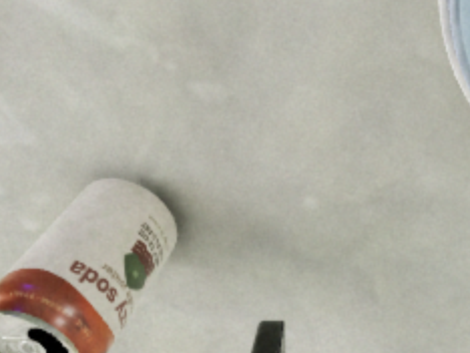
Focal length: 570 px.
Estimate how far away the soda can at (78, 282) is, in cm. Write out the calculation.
Actual span ≈ 6.4 cm
Endpoints: (34, 242), (124, 324)
Apparent span = √((124 - 34)² + (324 - 242)²) = 122 px
Depth = focal length × actual span / apparent span = 570 × 6.4 / 122 = 29.9 cm
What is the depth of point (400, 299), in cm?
37.9
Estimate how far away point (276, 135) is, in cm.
32.0
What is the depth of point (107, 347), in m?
0.297
